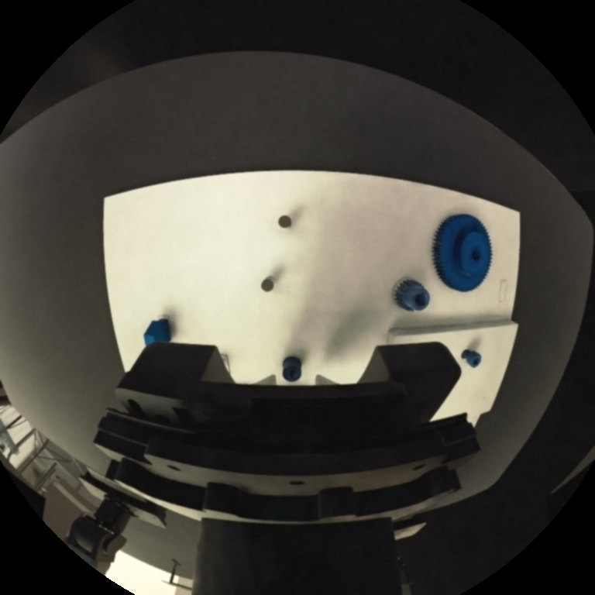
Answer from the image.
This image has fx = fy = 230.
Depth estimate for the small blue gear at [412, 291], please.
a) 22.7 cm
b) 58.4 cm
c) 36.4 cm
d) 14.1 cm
d) 14.1 cm

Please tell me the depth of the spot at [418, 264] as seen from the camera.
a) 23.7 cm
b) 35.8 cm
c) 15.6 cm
c) 15.6 cm

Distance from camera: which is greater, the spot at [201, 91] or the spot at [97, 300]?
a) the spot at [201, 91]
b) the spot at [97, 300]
b) the spot at [97, 300]

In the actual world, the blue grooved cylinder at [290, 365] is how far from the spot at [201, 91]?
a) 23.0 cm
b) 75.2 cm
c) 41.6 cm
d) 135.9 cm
a) 23.0 cm

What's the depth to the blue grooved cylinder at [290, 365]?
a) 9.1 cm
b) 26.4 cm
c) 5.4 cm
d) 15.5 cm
d) 15.5 cm

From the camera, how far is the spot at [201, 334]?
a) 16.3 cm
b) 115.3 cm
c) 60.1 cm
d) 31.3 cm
a) 16.3 cm

